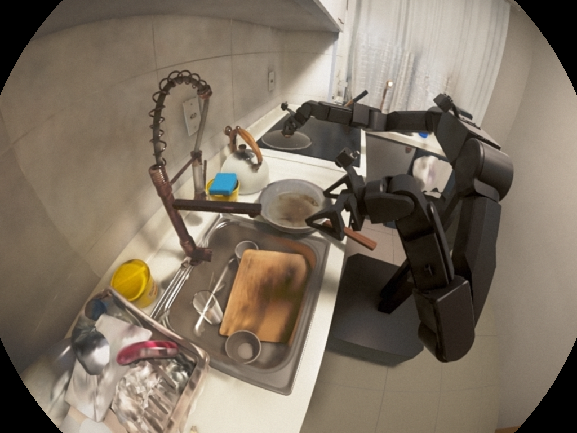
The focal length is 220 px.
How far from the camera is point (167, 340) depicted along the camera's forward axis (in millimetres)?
326

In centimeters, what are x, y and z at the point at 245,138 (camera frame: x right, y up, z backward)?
(-14.6, 26.4, -68.7)

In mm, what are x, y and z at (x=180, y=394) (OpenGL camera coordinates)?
(-194, -321, -259)

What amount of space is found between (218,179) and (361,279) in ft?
3.32

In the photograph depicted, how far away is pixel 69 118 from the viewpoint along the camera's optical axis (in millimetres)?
231

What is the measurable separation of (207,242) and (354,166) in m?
0.69

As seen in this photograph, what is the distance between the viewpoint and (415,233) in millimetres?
337

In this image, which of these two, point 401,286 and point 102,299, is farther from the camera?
point 401,286

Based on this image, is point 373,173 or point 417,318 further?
point 373,173

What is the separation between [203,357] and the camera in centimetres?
29.8

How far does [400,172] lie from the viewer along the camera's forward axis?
1.52 m

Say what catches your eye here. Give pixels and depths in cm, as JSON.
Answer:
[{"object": "small bowl", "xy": [236, 345], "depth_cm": 54.4}, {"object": "cutting board", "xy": [269, 279], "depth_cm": 64.1}, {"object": "dish rack", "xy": [176, 416], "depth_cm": 20.9}]

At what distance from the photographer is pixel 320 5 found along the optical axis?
398 millimetres

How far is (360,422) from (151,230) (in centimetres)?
142.2

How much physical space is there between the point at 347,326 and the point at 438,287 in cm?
84.2

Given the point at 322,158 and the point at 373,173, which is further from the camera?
the point at 373,173

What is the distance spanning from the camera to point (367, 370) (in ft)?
3.37

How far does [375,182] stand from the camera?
34.6 cm
